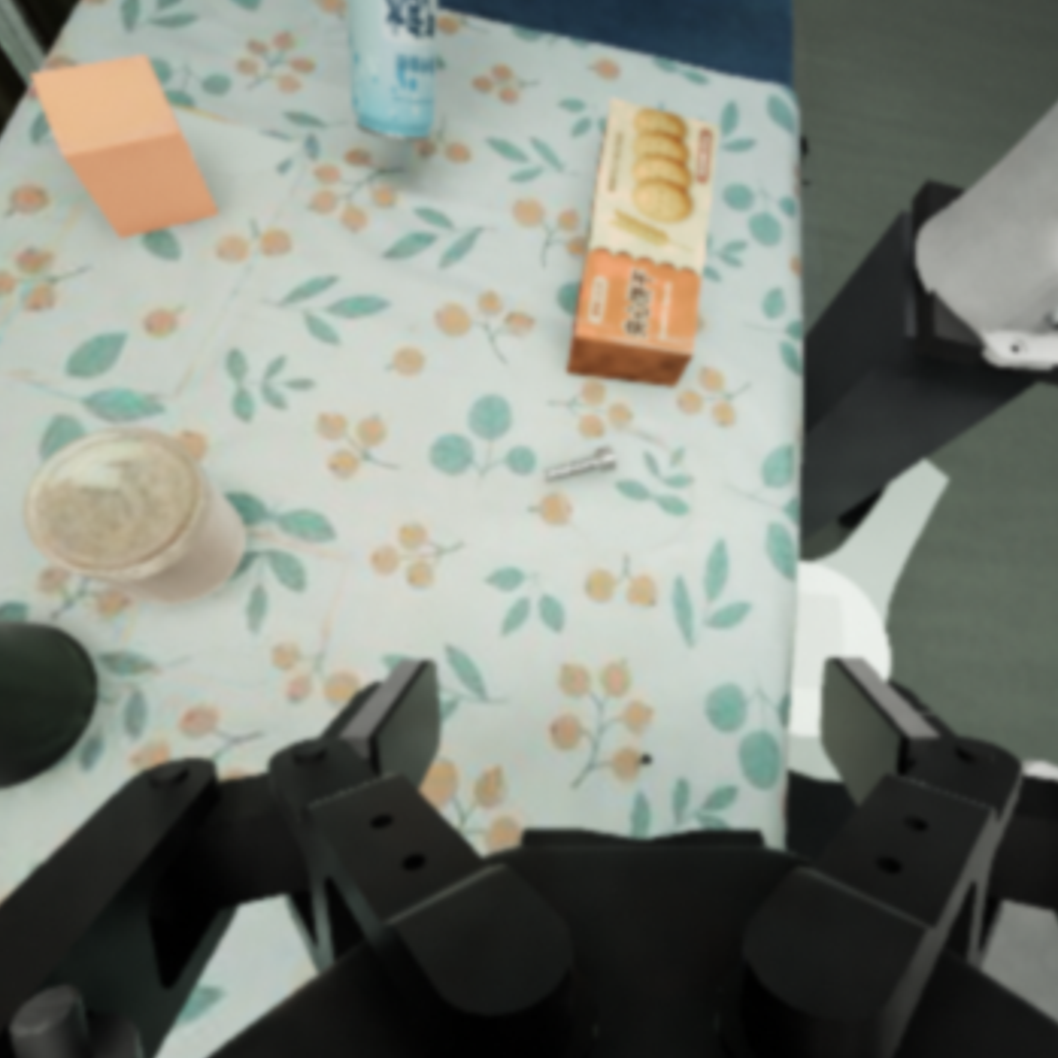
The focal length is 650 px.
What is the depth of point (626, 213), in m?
0.480
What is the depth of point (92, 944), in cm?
6.9
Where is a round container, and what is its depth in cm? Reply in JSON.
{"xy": [219, 559], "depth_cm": 37.3}
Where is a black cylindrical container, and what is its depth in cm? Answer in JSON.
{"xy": [4, 716], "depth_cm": 30.3}
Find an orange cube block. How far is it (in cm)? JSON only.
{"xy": [128, 174], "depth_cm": 42.0}
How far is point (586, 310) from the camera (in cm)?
44.7
